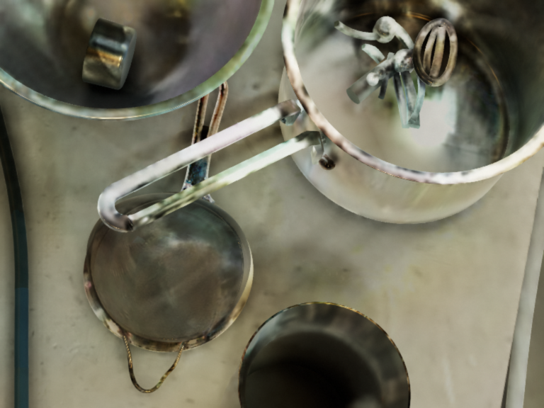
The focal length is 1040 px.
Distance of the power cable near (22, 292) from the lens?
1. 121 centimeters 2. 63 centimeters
2. 63 centimeters
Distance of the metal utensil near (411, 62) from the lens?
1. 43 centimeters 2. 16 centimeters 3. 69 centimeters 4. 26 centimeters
3. 69 centimeters
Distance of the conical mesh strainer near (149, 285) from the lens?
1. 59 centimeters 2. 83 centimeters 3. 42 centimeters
1. 59 centimeters
